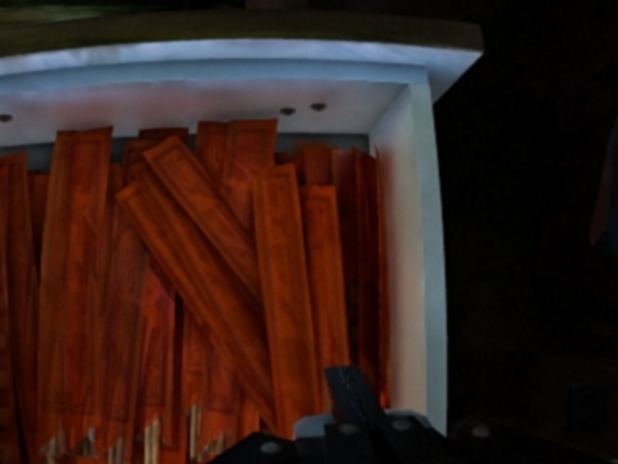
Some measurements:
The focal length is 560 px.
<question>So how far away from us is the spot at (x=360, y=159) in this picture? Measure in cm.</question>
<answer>37.7 centimeters</answer>
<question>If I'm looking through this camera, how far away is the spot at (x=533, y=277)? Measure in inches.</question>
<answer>46.2 inches</answer>
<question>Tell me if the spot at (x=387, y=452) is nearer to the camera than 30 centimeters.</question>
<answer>Yes</answer>
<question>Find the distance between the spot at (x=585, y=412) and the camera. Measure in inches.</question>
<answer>14.2 inches</answer>
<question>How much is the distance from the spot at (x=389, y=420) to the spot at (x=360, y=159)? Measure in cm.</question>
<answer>26.9 centimeters</answer>
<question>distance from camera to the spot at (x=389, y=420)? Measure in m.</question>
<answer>0.125 meters</answer>
